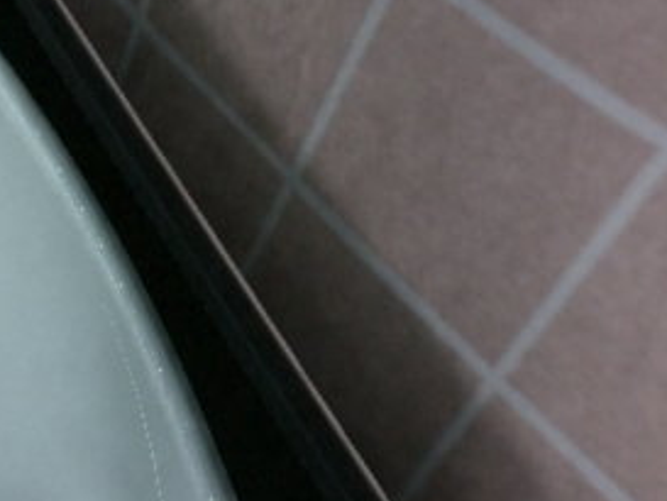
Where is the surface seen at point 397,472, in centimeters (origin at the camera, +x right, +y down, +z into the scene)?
(1.0, 3.5, 15.1)

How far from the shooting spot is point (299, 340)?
160 millimetres

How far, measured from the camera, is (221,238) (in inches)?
6.67

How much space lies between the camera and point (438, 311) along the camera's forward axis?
14.2 cm

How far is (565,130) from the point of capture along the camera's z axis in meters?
0.13

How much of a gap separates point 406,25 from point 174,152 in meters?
0.06

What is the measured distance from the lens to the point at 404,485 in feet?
0.49

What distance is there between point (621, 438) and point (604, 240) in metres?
0.03

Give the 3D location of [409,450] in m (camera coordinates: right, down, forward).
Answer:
(0.011, 0.031, 0.148)

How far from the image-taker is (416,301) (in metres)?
0.14

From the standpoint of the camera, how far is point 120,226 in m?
0.18

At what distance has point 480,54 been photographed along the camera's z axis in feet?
0.43

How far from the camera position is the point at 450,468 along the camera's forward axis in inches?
5.67

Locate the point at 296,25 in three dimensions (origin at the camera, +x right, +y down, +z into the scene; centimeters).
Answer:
(-0.6, -3.6, 15.2)
